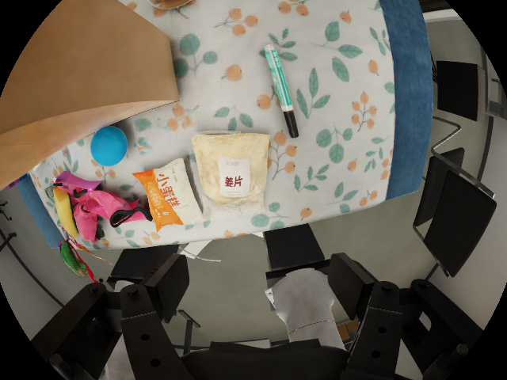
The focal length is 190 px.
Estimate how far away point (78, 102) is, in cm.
6.1
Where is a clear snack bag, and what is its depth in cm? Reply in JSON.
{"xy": [219, 161], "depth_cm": 24.9}
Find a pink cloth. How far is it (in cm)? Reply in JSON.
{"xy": [109, 211], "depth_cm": 23.7}
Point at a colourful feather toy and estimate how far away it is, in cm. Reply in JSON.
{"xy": [66, 248], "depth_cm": 26.1}
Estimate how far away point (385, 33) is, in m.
0.184
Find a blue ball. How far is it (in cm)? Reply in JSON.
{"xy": [106, 143], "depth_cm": 19.5}
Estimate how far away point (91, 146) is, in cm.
19.1
